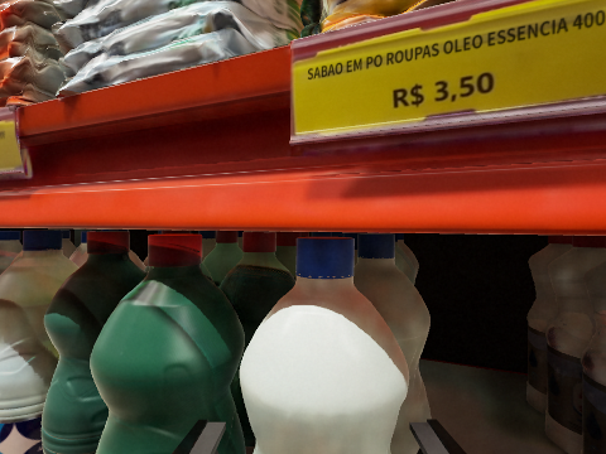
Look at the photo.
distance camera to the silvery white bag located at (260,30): 6 inches
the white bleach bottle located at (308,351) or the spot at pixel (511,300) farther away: The spot at pixel (511,300)
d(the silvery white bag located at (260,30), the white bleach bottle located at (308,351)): 6 inches
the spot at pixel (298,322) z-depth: 5 inches
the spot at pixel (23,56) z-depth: 7 inches
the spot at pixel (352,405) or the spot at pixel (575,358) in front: The spot at pixel (352,405)
